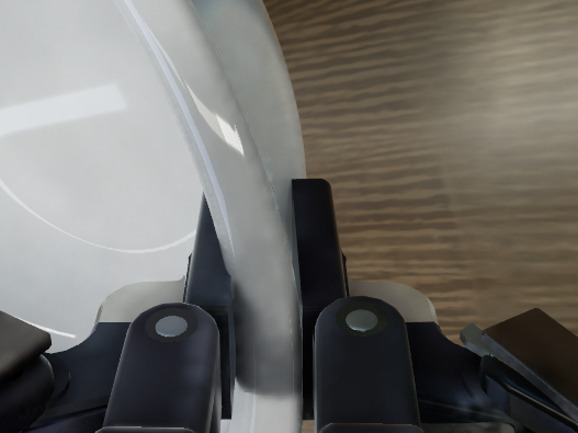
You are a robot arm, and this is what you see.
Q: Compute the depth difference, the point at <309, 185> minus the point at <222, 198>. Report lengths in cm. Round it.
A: 3 cm
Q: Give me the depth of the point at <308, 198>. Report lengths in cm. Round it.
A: 16 cm
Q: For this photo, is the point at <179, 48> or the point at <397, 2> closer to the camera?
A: the point at <179, 48>
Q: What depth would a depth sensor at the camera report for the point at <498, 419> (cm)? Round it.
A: 12 cm
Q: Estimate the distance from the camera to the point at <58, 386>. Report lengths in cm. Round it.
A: 12 cm
